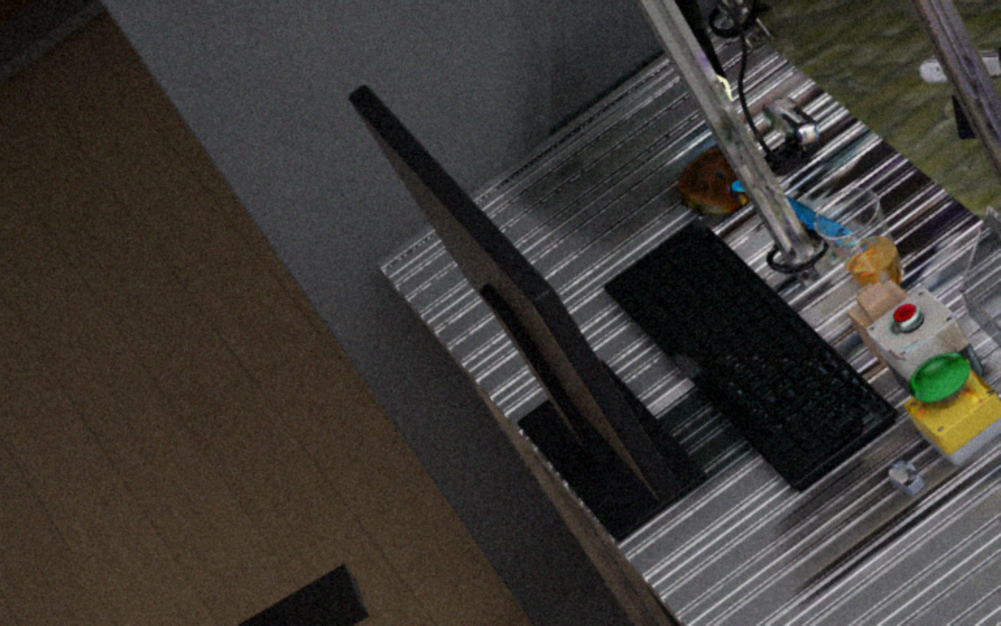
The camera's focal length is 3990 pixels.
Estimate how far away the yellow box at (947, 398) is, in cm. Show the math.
Physical size ≈ 10.1 cm
Endpoints: (921, 363), (983, 445)
Apparent size = √((983 - 921)² + (445 - 363)²) = 103 px
Depth = focal length × physical size / apparent size = 3990 × 10.1 / 103 = 391.3 cm
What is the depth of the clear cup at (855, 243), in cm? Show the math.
Physical size ≈ 6.3 cm
Endpoints: (833, 251), (890, 231)
Apparent size = √((890 - 833)² + (251 - 231)²) = 60 px
Depth = focal length × physical size / apparent size = 3990 × 6.3 / 60 = 418.9 cm
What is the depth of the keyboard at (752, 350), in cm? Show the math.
Physical size ≈ 13.4 cm
Endpoints: (704, 396), (795, 310)
Apparent size = √((795 - 704)² + (396 - 310)²) = 125 px
Depth = focal length × physical size / apparent size = 3990 × 13.4 / 125 = 427.7 cm
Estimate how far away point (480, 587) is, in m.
5.330
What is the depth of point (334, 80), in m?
4.529
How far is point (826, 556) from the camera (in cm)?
393.6
